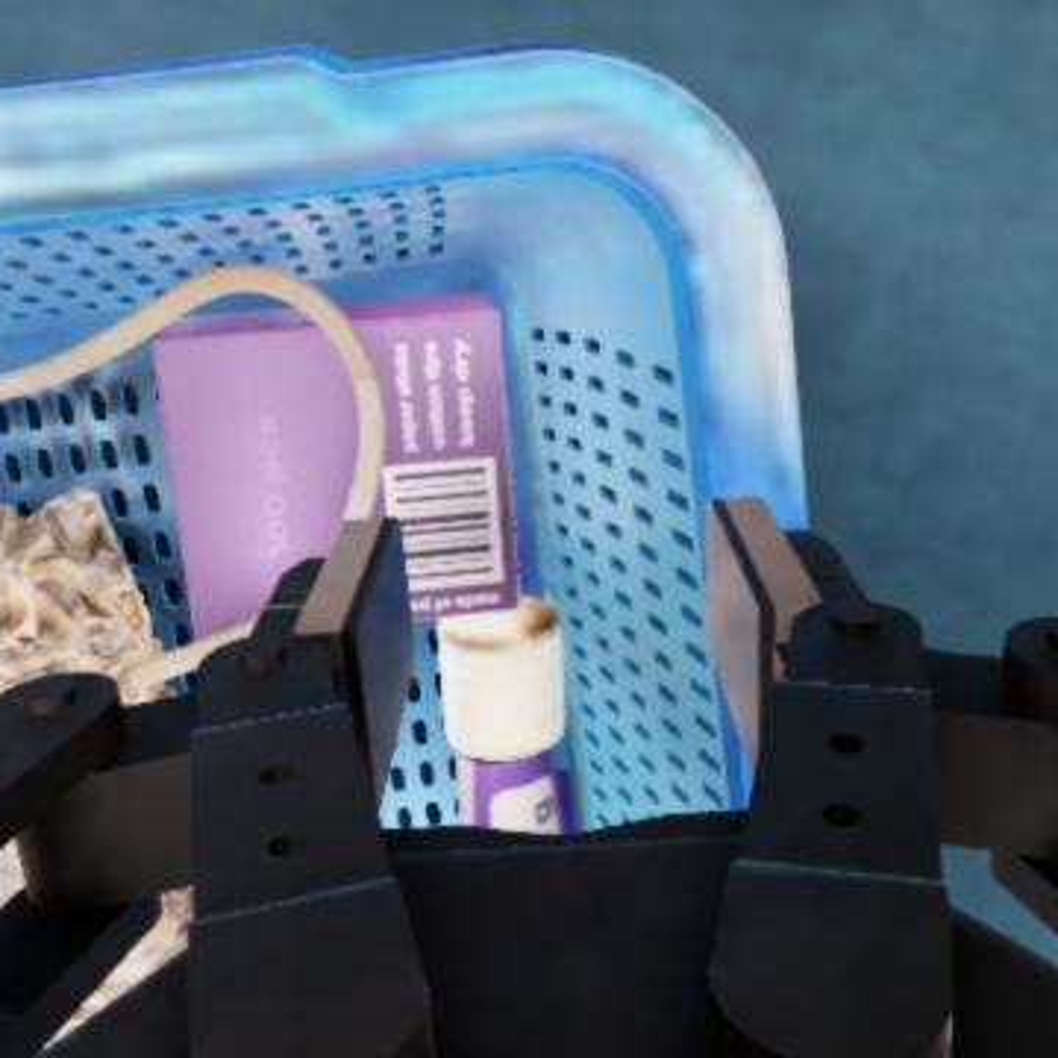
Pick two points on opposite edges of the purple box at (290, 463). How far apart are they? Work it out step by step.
True size ≈ 3.8 cm
Edges: (171, 481), (357, 453)
Apparent size = √((357 - 171)² + (481 - 453)²) = 188 px
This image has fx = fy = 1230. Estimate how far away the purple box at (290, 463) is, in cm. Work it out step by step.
Depth = focal length · true size / apparent size = 1230 · 3.8 / 188 = 24.9 cm
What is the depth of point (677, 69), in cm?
28.7
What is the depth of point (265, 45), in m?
0.273
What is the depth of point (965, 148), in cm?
30.0
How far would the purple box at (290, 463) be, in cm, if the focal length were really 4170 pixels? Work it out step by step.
Depth = focal length · true size / apparent size = 4170 · 3.8 / 188 = 84.3 cm
